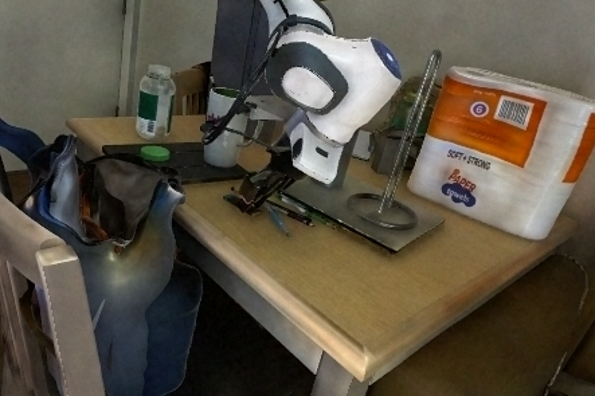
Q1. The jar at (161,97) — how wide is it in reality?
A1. 77 mm.

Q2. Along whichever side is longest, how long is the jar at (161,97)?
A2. 172 mm.

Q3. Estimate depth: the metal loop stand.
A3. 848 mm.

